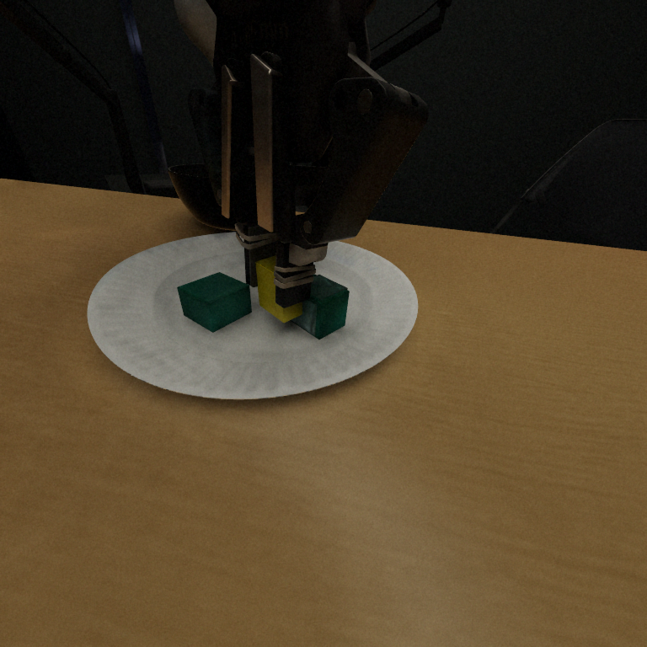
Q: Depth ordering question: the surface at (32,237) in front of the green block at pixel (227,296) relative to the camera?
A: No.
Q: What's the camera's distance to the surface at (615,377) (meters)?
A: 0.174
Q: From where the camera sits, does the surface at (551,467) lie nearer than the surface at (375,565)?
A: No.
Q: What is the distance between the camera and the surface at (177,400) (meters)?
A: 0.138
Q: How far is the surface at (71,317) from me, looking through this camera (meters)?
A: 0.189
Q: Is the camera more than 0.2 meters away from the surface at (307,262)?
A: No.
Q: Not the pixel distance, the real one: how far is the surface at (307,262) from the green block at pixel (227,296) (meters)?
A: 0.068
